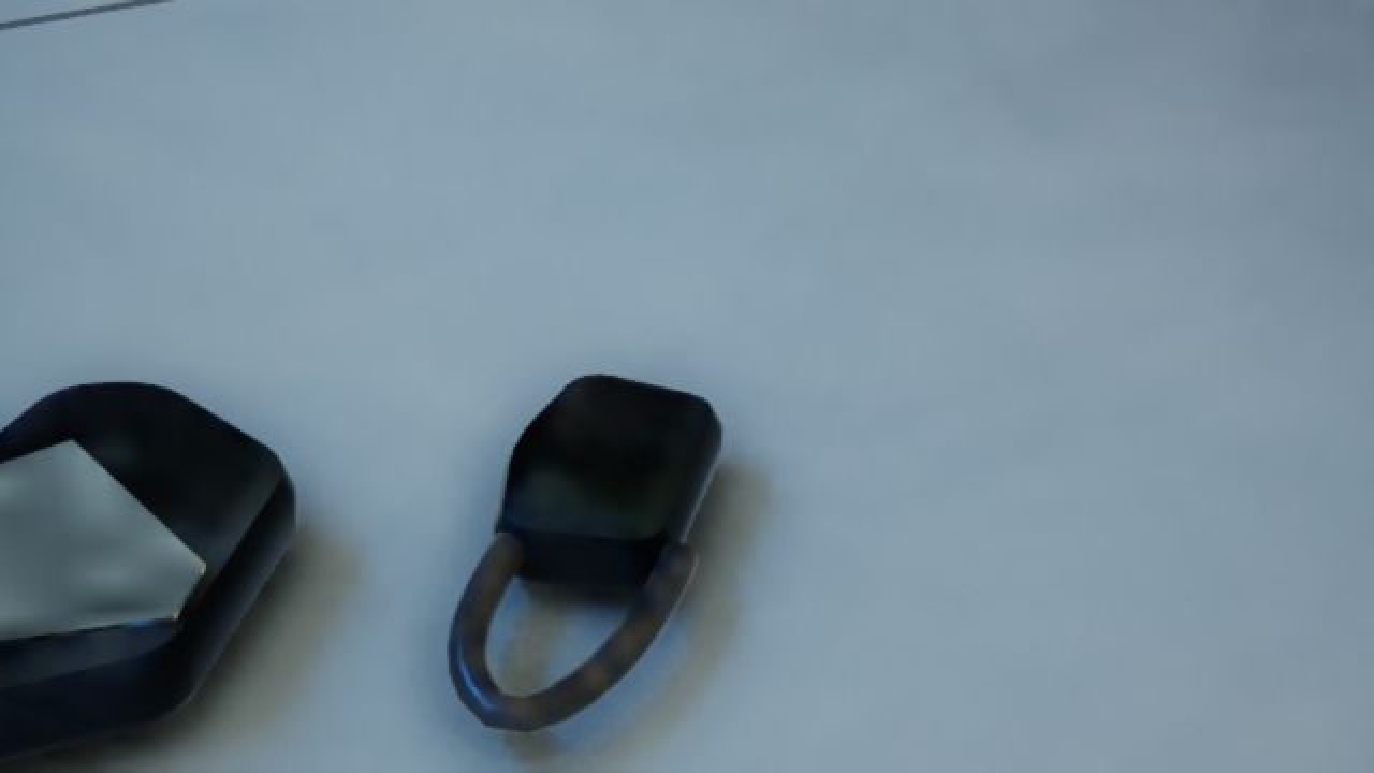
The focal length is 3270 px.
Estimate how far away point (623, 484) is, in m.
0.35
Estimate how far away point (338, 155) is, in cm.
41.7
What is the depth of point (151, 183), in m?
0.41
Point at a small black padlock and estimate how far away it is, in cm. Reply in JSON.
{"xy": [632, 467], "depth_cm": 35.5}
